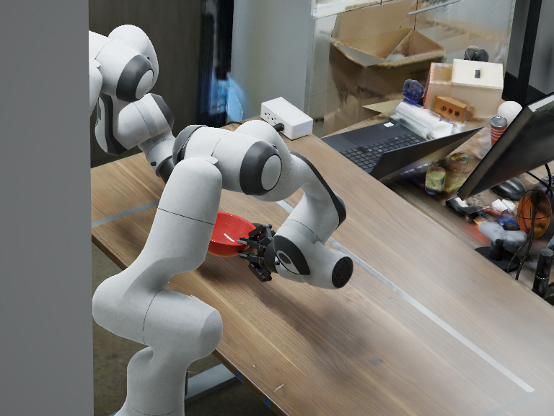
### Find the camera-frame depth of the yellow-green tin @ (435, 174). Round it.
Approximately 14 ft

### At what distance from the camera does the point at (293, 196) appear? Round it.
Approximately 13 ft

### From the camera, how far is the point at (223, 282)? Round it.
Approximately 12 ft

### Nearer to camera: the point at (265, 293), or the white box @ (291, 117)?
The point at (265, 293)

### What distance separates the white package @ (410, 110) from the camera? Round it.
Approximately 15 ft

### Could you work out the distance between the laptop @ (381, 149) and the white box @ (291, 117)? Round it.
Approximately 1 ft

